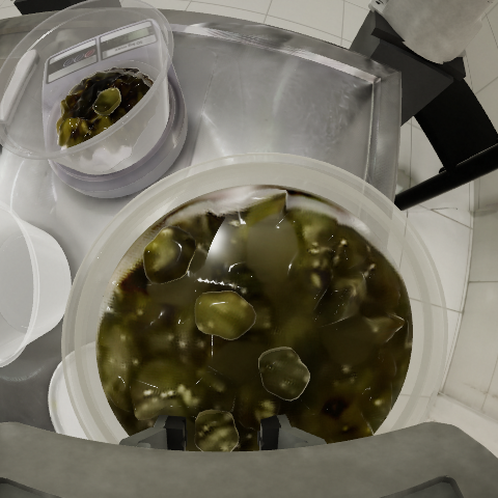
In the end effector frame, what up/down move lines me up with the clear round container seen at (33, 73), in m? Up: 0.262 meters
what's the forward distance to the clear round container seen at (33, 73) from the fingertips along the approach axis
Measure in m. Around 0.044 meters
you're the gripper. is pixel (180, 139) less than 0.4 meters from your fingertips? Yes
